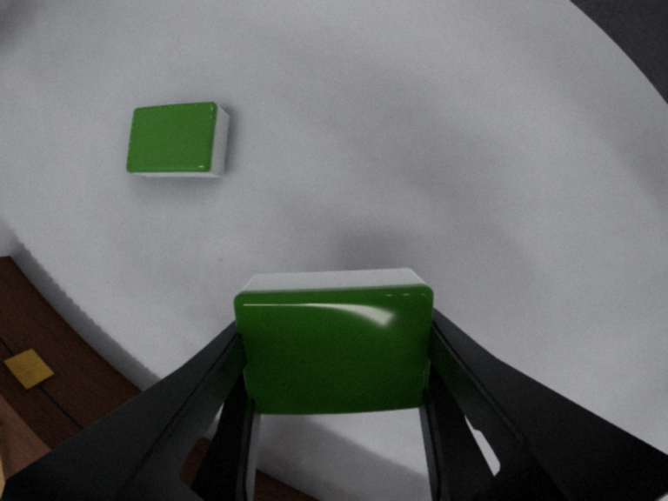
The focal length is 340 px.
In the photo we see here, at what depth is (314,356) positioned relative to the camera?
8.5 centimetres

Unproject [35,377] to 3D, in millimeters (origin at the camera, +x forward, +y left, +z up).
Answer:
(132, 174, -73)

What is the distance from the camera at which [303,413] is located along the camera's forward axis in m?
0.088

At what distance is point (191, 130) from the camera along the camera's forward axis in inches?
6.08

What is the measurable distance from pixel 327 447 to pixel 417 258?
0.445 ft

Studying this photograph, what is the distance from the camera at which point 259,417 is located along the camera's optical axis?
0.294 feet

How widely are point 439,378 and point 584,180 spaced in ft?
0.600

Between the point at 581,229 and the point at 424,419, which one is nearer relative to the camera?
the point at 424,419

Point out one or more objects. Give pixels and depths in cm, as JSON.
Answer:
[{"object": "green mahjong tile", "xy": [377, 357], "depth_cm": 8.5}]

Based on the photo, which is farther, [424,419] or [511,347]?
[511,347]

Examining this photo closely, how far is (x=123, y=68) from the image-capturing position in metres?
0.177

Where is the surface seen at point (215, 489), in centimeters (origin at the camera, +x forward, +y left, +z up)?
(6.9, 3.1, -6.3)

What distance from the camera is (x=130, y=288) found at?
0.622ft

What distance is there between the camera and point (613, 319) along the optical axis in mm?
186

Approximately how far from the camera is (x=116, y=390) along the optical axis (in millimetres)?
178

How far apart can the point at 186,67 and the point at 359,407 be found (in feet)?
0.682

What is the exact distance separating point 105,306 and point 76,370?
0.049 metres

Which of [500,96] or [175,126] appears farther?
[500,96]
